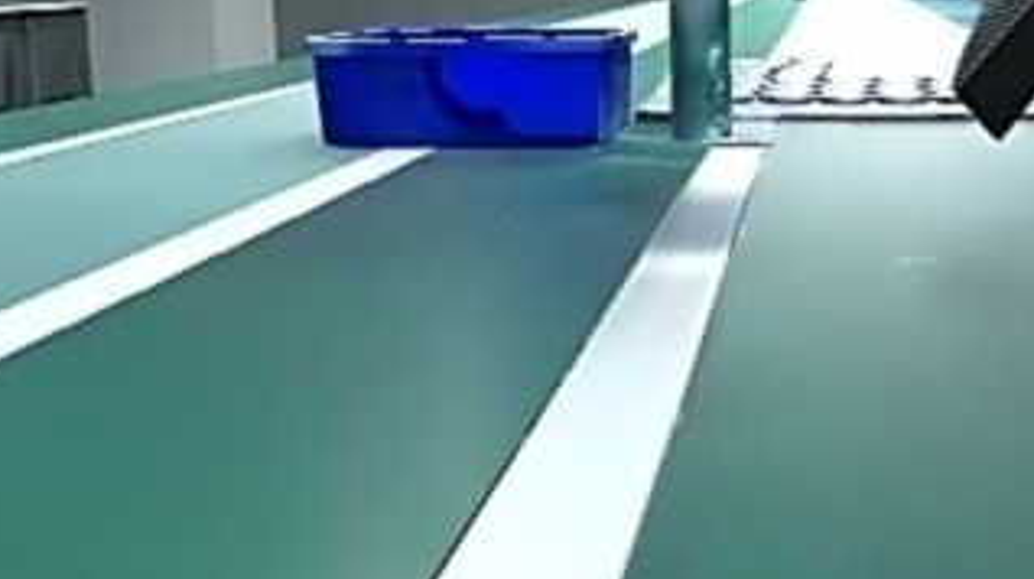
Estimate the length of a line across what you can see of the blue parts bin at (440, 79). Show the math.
True size ~ 21.5 cm
Opposite edges: (316, 87), (629, 87)
Apparent size = 629 - 316 = 313 px
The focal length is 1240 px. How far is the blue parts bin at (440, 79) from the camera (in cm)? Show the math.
Depth = focal length * true size / apparent size = 1240 * 21.5 / 313 = 85.2 cm
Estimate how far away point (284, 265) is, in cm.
52.2
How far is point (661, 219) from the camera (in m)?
0.602
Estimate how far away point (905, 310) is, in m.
0.447
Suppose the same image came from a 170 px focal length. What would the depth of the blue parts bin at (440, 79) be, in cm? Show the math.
Depth = focal length * true size / apparent size = 170 * 21.5 / 313 = 11.7 cm
